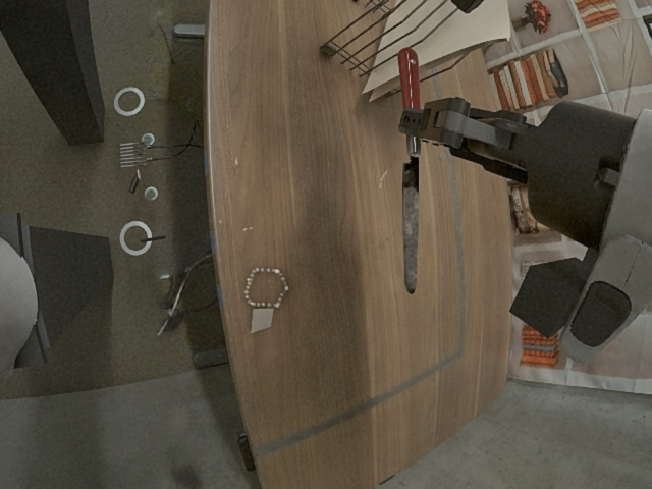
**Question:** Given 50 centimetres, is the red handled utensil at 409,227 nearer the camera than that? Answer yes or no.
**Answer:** yes

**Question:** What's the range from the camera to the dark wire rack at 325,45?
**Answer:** 43 centimetres.

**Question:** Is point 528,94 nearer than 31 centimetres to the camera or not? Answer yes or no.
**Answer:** no

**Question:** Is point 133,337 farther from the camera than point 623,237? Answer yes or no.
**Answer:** yes

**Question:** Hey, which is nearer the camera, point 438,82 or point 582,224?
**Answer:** Point 582,224 is closer to the camera.

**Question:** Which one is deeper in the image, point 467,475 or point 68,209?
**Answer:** I think point 68,209.

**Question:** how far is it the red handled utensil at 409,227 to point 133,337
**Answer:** I'd say 117 centimetres.

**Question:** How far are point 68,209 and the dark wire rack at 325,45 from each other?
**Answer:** I get 106 centimetres.

